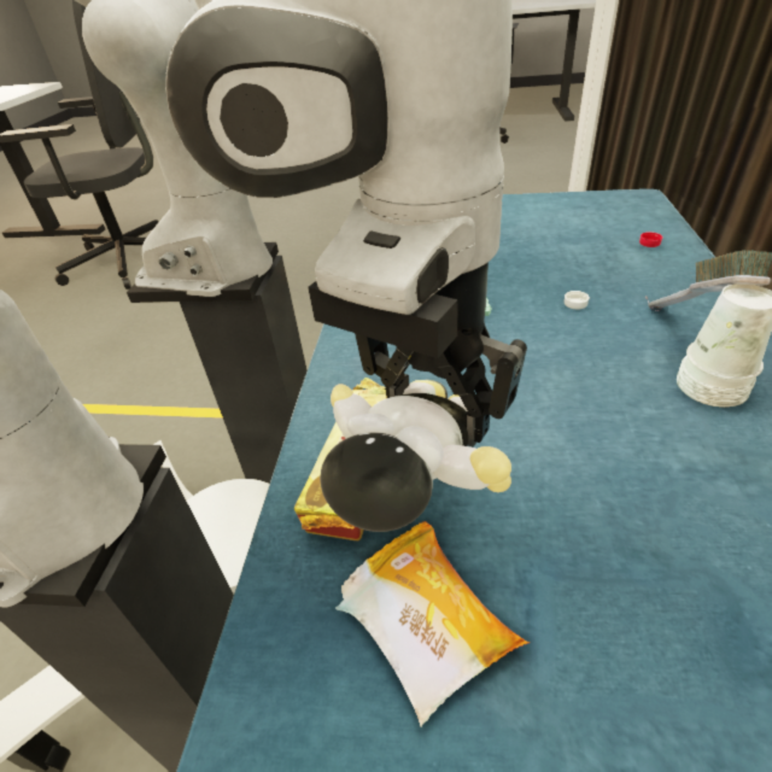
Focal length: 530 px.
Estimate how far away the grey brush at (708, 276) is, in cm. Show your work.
Physical size ≈ 3.7 cm
Endpoints: (705, 259), (712, 291)
Apparent size = √((712 − 705)² + (291 − 259)²) = 33 px
Distance from the camera = focal length × physical size / apparent size = 530 × 3.7 / 33 = 59.4 cm
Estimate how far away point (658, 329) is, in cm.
67.9
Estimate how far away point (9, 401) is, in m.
0.380
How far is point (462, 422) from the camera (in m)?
0.424
